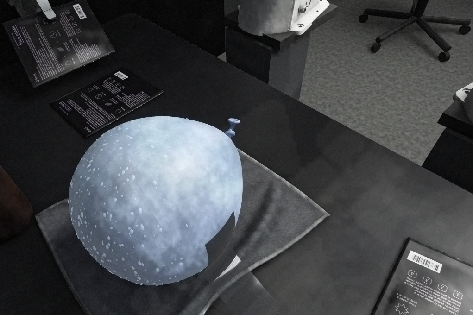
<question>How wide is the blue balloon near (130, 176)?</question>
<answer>17.2 centimeters wide.</answer>
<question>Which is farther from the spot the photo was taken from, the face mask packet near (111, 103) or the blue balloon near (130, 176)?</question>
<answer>the face mask packet</answer>
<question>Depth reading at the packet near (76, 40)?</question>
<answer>70.7 centimeters from the camera.</answer>
